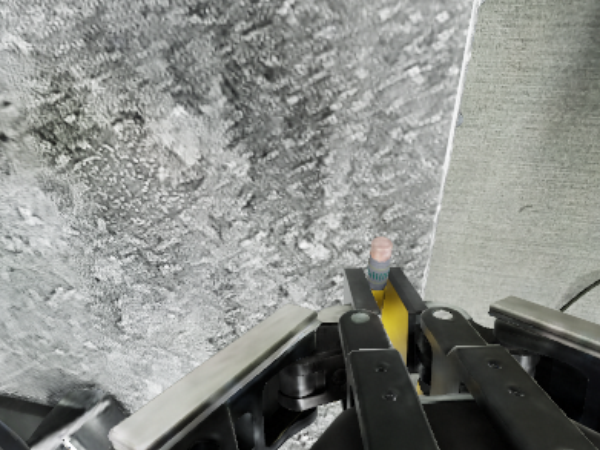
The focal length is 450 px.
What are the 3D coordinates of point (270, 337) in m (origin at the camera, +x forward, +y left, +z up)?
(0.109, 0.007, -0.027)

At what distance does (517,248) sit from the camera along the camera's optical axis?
3.863 ft

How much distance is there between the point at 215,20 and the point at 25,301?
10.10 inches

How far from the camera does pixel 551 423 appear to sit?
0.079 meters

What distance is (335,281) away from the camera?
0.852ft

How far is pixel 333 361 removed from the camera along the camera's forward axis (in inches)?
4.68

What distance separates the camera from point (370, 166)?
0.720ft

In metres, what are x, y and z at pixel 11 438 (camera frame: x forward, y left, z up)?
(0.067, 0.044, -0.032)

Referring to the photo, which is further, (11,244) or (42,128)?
(11,244)

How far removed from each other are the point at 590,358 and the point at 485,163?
106.2 centimetres

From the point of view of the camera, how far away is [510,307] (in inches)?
4.72

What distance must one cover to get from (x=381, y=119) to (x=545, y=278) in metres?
1.189

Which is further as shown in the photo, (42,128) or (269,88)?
(42,128)

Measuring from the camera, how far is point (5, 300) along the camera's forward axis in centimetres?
33.3

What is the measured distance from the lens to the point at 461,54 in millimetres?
186

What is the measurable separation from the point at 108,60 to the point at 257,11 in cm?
8.0

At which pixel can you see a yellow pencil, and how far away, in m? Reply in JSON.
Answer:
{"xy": [384, 255], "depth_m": 0.146}

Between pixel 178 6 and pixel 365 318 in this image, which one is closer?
pixel 365 318
